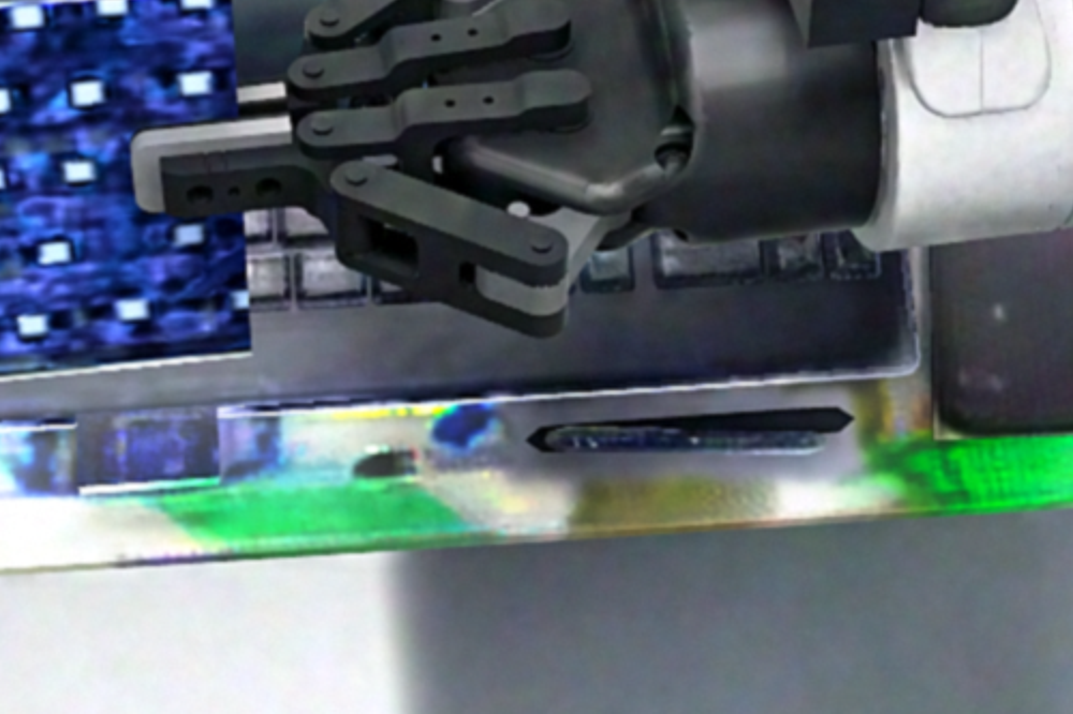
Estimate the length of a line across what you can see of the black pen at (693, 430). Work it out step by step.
Real span ~ 9.9 cm
Edge pixels: (536, 430), (843, 430)
Apparent span = 843 - 536 = 307 px
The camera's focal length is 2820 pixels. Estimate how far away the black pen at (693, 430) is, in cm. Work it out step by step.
Distance = focal length * real span / apparent span = 2820 * 9.9 / 307 = 90.9 cm
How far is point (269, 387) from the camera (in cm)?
88.4
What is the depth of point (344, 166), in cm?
65.1
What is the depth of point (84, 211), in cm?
67.6
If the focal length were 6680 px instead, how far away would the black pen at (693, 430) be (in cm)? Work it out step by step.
Distance = focal length * real span / apparent span = 6680 * 9.9 / 307 = 215.4 cm
